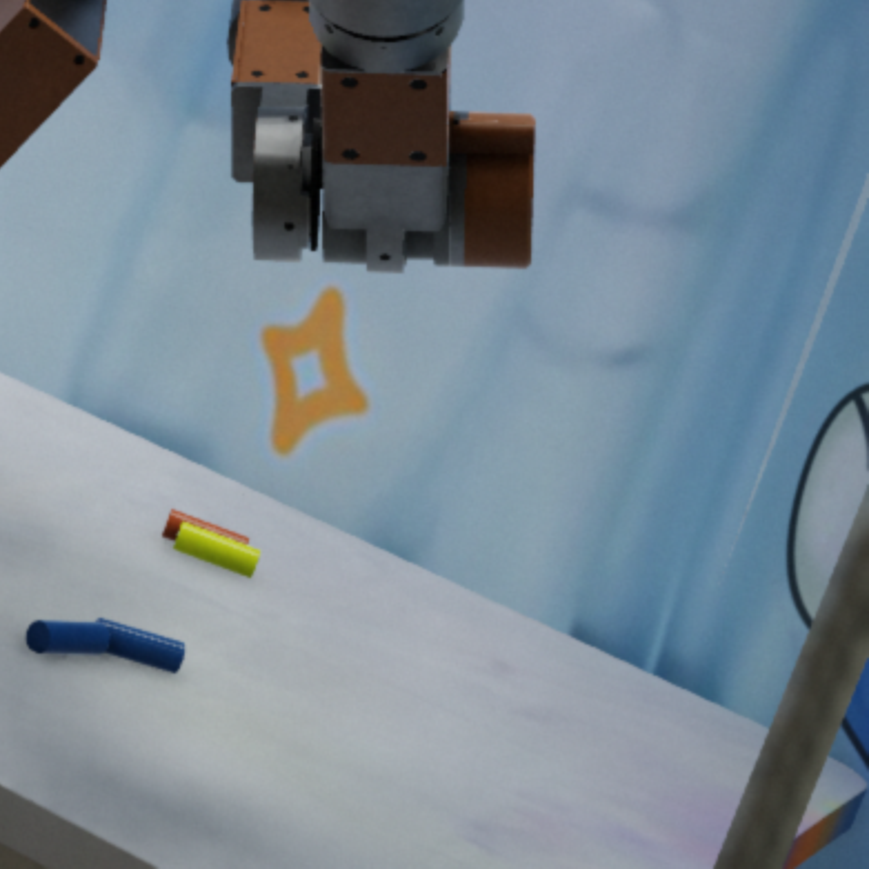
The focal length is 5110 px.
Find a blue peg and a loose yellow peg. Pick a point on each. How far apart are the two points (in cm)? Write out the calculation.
Blue peg: pixel (125, 638), depth ≈ 223.0 cm
Loose yellow peg: pixel (243, 561), depth ≈ 244.0 cm
Offset in the image plane ≈ 6.4 cm
Depth offset = 244.0 - 223.0 = 21.0 cm
Distance = √(offset in the image plane² + depth offset²) = √(6.4² + 21.0²) = 22.0 cm
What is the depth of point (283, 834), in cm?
207.1
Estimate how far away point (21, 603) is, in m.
2.264
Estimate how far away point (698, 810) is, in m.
2.327
